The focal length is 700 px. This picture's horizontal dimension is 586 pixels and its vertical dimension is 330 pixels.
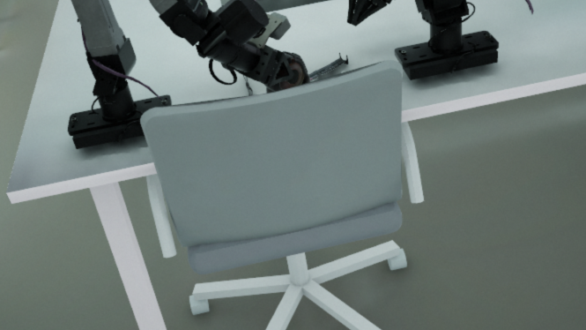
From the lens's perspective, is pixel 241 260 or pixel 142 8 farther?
pixel 142 8

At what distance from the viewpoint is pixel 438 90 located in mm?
1363

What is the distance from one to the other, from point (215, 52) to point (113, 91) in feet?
0.704

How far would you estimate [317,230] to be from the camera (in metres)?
1.470

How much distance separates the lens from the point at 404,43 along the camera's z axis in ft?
5.049

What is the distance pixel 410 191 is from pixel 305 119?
0.363m

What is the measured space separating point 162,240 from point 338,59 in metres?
0.528

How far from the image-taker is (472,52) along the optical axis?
1.372 m

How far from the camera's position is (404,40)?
1.553 metres

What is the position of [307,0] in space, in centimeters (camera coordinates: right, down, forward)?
(4.1, -44.6, 189.8)

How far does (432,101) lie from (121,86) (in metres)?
0.590

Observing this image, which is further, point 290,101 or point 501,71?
point 501,71

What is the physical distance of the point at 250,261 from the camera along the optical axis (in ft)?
4.845

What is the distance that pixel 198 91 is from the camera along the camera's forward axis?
58.74 inches

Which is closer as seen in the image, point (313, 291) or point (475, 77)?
point (475, 77)

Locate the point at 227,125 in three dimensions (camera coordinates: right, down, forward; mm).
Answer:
(-108, -65, 1166)

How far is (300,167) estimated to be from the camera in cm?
130.5
